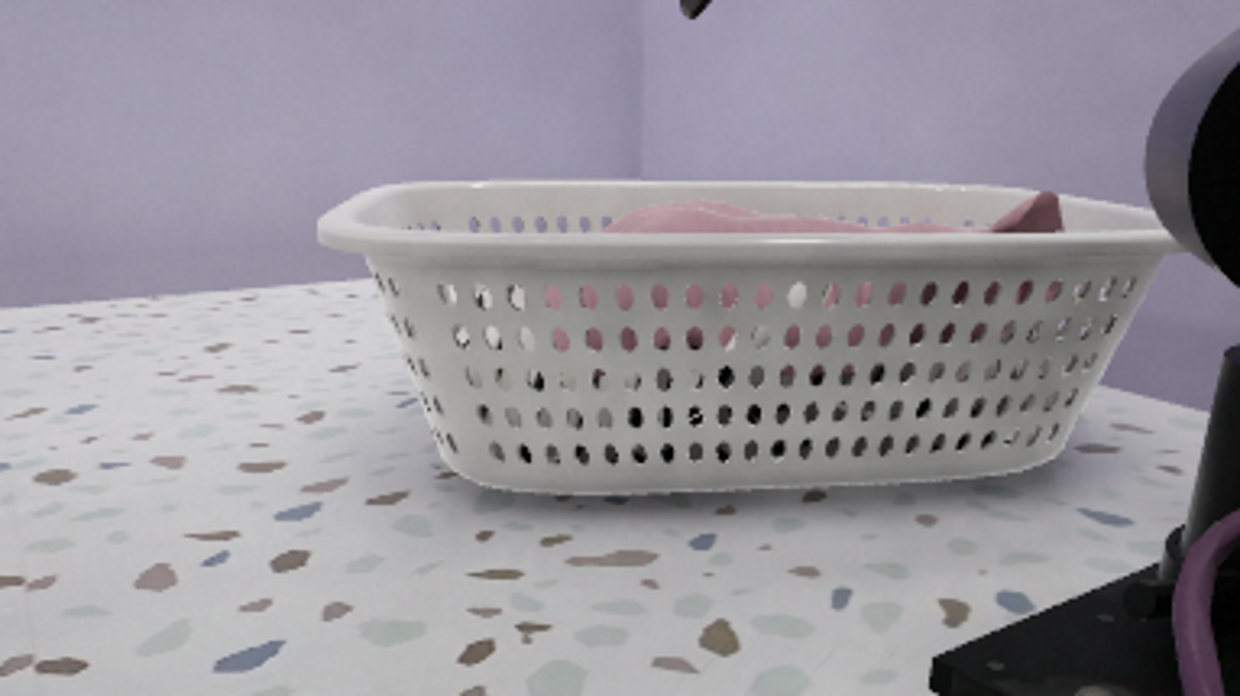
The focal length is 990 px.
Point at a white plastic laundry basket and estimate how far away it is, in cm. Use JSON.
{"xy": [416, 302], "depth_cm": 33.7}
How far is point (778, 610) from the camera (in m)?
0.299
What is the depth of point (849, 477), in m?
0.385
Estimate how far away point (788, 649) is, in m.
0.278
